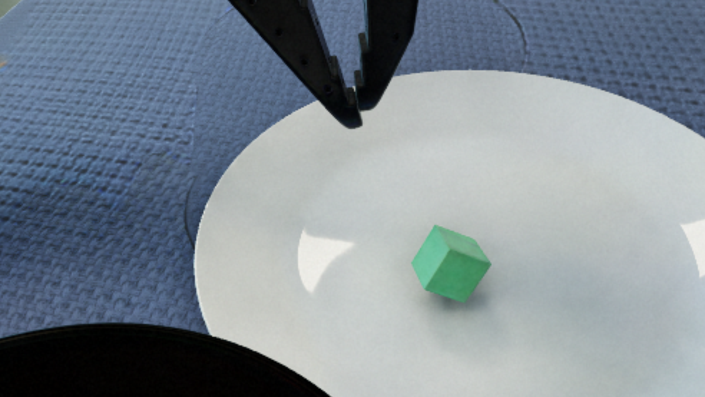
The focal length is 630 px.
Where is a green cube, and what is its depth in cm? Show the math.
Pixel: (442, 255)
Opposite edges: (421, 246), (478, 282)
Apparent size = √((478 - 421)² + (282 - 246)²) = 67 px
Physical size ≈ 2.7 cm
Depth = focal length × physical size / apparent size = 630 × 2.7 / 67 = 25.4 cm
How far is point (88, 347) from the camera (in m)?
0.159
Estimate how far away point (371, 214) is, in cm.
30.1
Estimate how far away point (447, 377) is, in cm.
23.9
